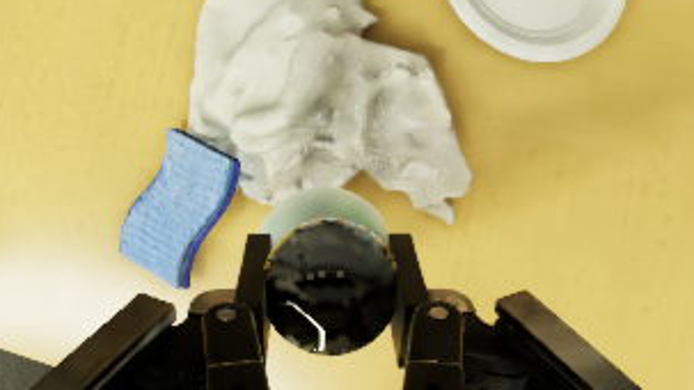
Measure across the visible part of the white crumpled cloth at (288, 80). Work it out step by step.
Actual size ≈ 19.4 cm
Edge pixels: (195, 71), (446, 97)
Apparent size = sqrt((446 - 195)^2 + (97 - 71)^2) = 252 px
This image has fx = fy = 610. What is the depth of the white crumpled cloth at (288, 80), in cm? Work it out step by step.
Depth = focal length * actual size / apparent size = 610 * 19.4 / 252 = 47.0 cm
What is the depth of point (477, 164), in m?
0.479
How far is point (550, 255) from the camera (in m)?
0.471
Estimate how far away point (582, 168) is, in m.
0.476
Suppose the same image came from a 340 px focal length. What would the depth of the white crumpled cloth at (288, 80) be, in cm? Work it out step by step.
Depth = focal length * actual size / apparent size = 340 * 19.4 / 252 = 26.2 cm
